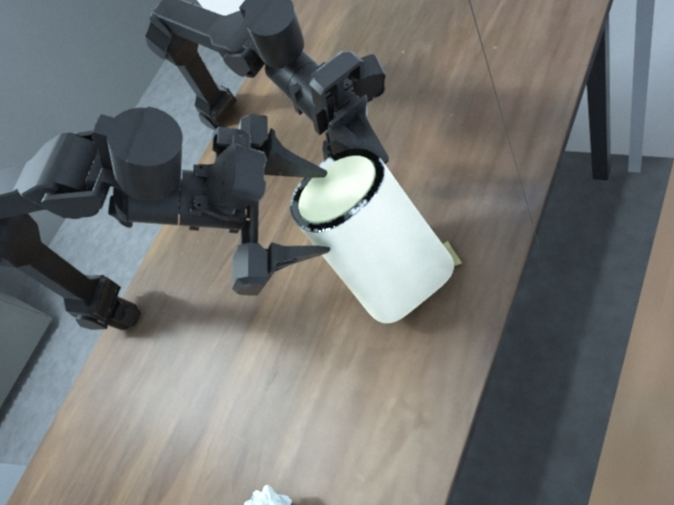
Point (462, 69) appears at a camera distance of 804 mm.
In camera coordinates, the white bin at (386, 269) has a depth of 544 mm.
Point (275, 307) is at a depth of 767 mm.
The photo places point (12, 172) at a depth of 480 mm.
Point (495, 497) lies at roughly 1154 mm from the camera.
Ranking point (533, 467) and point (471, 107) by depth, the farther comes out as point (533, 467).
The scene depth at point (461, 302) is 625 mm.
